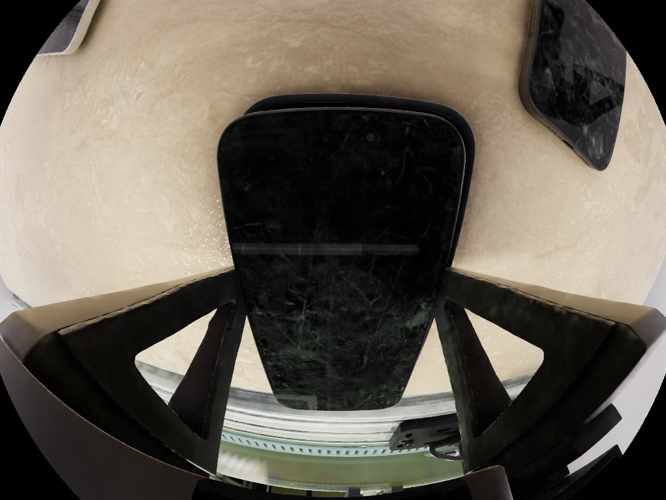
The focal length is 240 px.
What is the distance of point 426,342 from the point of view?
0.403 ft

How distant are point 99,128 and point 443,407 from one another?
1.023 feet

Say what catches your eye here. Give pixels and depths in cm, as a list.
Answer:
- black phone [308,187]: 6.4 cm

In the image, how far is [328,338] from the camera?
91 mm

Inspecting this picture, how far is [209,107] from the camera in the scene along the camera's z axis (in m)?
0.072

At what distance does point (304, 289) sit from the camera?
0.080 m

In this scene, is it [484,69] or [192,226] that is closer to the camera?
[484,69]

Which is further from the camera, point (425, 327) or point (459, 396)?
point (425, 327)

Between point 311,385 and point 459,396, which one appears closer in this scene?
point 459,396

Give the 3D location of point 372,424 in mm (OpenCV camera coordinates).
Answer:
(36, 157, 181)

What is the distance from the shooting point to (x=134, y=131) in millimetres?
74

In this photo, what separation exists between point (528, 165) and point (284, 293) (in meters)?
0.112

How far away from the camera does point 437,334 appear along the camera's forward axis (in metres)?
0.120

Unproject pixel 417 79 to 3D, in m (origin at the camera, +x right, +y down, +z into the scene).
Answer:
(0.029, -0.058, 0.067)

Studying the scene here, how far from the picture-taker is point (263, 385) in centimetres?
14.9

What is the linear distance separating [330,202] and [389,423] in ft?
0.695

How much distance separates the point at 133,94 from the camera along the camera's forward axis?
0.066 metres

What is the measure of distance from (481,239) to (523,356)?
0.414ft
